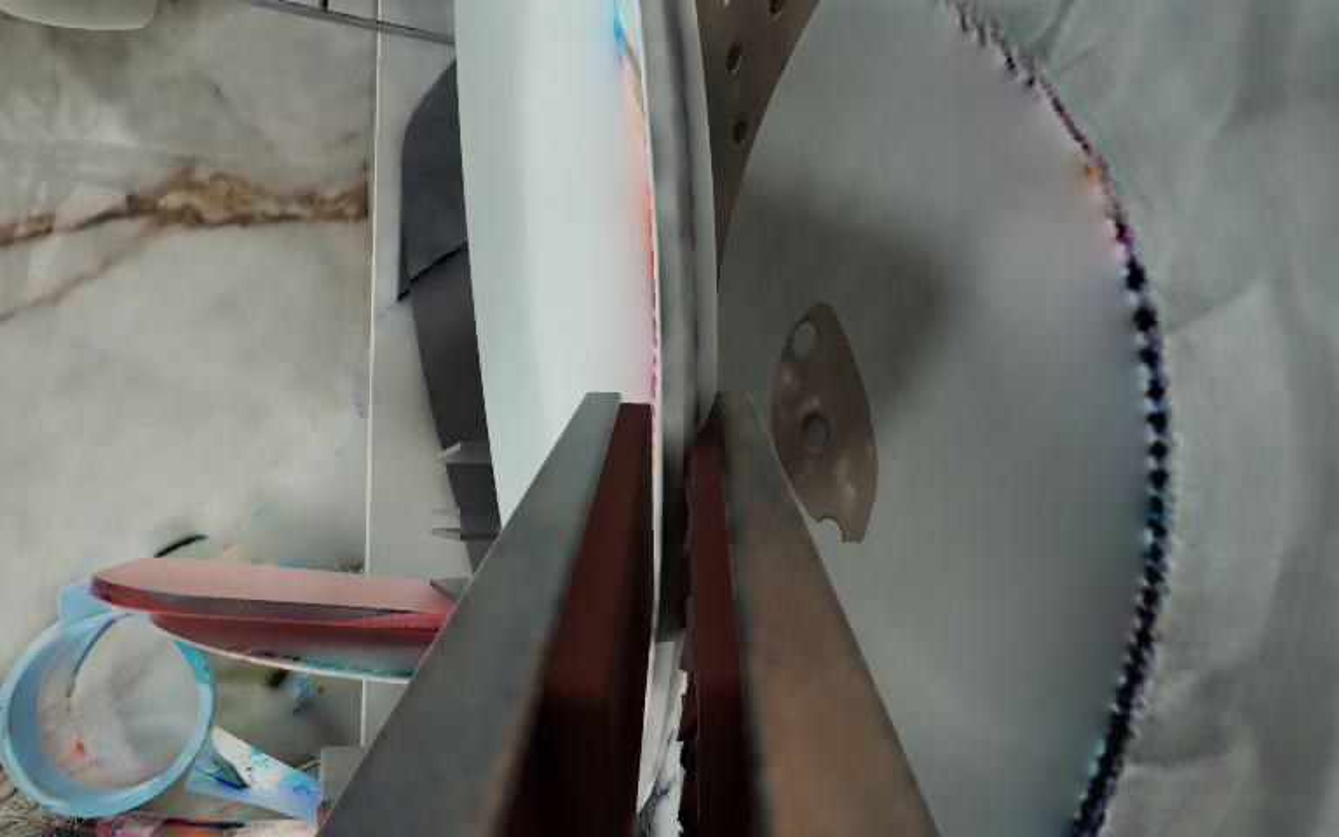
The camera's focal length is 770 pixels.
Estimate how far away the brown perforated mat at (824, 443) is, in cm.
20.9
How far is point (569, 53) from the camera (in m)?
0.14
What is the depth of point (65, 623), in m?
0.39
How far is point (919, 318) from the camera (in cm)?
17.2
